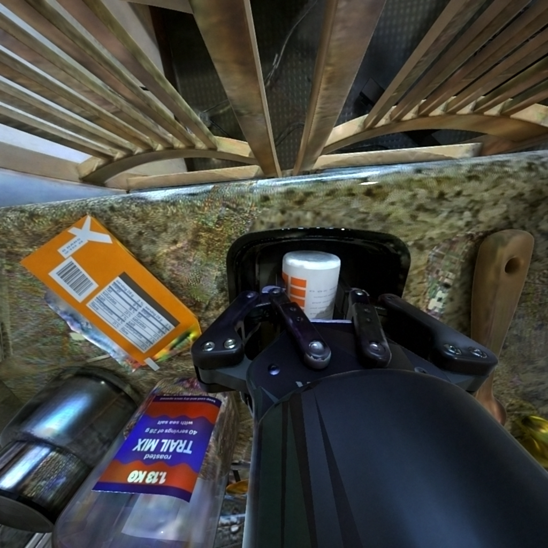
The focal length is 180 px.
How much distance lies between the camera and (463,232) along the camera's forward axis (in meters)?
0.164

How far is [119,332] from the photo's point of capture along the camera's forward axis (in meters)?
0.180

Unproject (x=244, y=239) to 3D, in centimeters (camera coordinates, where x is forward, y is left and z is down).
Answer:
(13.6, 2.3, -2.7)

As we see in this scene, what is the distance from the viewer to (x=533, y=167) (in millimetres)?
143

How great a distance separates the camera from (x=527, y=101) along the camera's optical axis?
274 millimetres

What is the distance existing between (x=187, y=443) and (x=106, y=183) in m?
0.596

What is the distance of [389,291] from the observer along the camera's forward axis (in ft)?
0.494

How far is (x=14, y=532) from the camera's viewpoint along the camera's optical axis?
1.005 feet

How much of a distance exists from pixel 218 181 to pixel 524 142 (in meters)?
0.663

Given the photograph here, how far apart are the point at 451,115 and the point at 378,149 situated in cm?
74.2

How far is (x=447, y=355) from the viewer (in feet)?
0.255

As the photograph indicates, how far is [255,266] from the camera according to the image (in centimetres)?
18.6

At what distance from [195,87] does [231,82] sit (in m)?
1.100

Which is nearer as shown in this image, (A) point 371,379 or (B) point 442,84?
(A) point 371,379

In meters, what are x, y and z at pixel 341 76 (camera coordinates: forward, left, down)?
(0.164, -0.063, -0.185)

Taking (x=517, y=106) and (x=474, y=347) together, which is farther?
(x=517, y=106)
